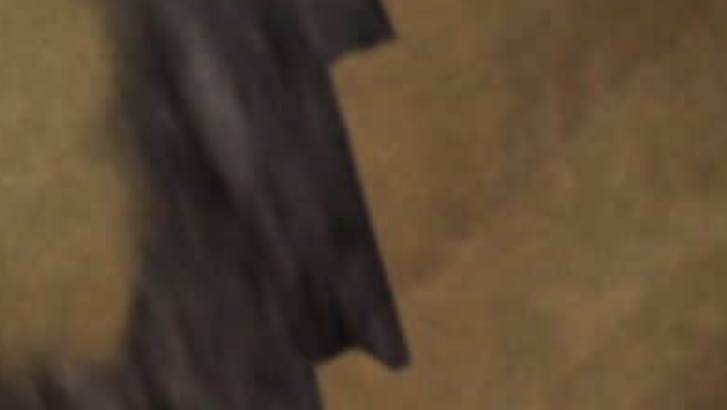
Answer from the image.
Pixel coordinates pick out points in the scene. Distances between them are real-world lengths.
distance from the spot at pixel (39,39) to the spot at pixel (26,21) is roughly 0.1 inches
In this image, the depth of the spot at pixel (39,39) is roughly 4.6 inches.
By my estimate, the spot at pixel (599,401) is 5.2 inches from the camera.
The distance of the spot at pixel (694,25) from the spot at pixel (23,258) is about 3.2 inches.
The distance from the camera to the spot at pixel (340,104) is 4.8 inches.
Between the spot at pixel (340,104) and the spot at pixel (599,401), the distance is 1.9 inches.
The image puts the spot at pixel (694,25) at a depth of 4.9 inches.
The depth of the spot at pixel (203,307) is 4.9 inches.
